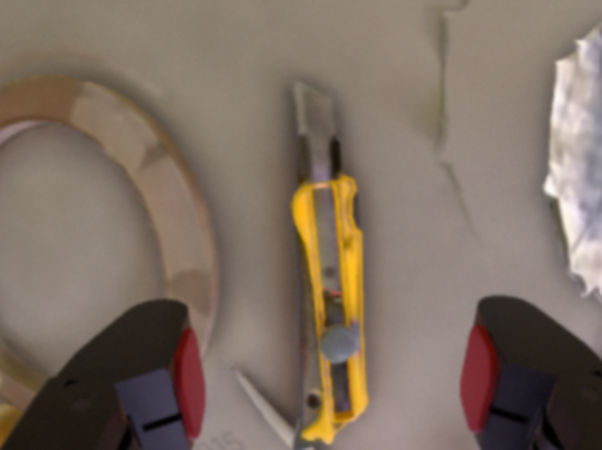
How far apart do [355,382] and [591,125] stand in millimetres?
188

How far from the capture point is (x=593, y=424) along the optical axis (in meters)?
0.073

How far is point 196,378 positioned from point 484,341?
97mm

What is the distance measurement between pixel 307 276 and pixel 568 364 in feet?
0.403

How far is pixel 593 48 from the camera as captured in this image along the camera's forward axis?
0.169 m

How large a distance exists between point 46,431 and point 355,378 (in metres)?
0.158

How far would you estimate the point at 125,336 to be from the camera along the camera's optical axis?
124mm

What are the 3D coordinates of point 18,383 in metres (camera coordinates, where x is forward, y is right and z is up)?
(0.209, -0.184, -0.095)

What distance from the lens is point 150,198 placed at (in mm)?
185

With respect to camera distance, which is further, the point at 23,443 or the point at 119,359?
the point at 119,359

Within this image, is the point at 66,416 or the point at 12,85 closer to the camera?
the point at 66,416

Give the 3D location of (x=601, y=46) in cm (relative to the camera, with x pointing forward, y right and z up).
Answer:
(16.9, 15.8, 10.2)

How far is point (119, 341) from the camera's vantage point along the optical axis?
121 mm

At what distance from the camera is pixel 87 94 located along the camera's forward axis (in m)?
0.177

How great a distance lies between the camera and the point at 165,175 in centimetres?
18.3

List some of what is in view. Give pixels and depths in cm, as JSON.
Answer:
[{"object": "flat brown ring", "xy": [183, 257], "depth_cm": 18.9}]

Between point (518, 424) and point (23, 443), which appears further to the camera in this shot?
point (518, 424)

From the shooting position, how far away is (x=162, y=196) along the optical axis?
185 mm
